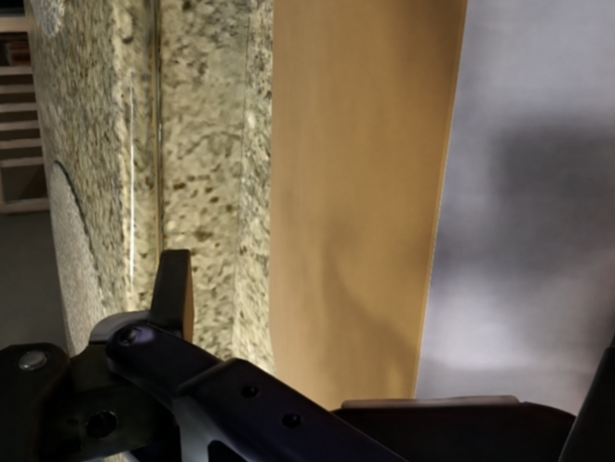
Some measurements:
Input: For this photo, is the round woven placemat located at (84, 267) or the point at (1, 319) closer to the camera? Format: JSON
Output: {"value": "round woven placemat located at (84, 267)"}
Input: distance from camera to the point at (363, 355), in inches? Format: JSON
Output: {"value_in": 7.0}
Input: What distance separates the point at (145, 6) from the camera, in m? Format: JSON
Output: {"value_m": 0.441}
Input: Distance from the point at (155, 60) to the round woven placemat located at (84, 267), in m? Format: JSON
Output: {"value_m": 0.359}
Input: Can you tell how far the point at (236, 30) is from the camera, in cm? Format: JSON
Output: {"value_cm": 50.0}
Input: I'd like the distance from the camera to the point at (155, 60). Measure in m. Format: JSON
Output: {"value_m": 0.483}
